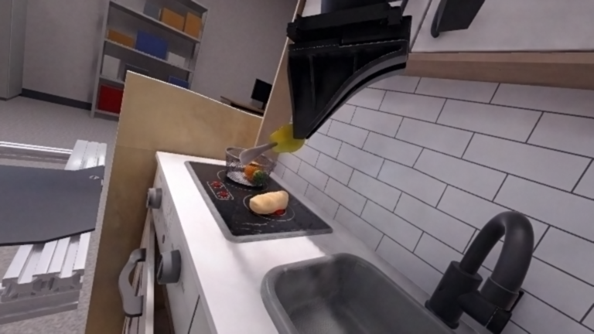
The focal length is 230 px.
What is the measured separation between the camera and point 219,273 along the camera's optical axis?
220 millimetres

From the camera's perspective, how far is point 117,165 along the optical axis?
451 mm

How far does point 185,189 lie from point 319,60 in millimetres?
282

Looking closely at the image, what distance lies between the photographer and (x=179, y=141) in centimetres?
49.8

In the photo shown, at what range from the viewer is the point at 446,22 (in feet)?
0.650

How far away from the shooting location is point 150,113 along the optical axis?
17.66 inches

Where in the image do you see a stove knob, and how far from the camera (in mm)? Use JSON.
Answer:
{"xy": [170, 260], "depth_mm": 271}

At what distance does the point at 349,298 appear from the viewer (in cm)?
31.9

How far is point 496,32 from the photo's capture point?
0.234 meters

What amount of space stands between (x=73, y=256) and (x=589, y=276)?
0.459 metres

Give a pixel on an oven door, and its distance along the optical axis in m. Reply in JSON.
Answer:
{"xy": [136, 313], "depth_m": 0.304}

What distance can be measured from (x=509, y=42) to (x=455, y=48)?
1.87 inches

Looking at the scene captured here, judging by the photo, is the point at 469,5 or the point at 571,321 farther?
the point at 571,321

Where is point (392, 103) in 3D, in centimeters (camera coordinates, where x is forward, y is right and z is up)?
(38.0, 16.1, 10.6)

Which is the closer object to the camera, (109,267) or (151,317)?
(151,317)

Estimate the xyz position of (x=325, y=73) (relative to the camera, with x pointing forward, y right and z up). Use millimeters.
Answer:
(209, 26, 86)

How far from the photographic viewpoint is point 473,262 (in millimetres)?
248

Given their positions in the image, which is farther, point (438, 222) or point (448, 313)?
point (438, 222)

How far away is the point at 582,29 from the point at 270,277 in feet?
1.157

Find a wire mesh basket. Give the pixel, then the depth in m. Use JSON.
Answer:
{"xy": [242, 182], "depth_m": 0.449}
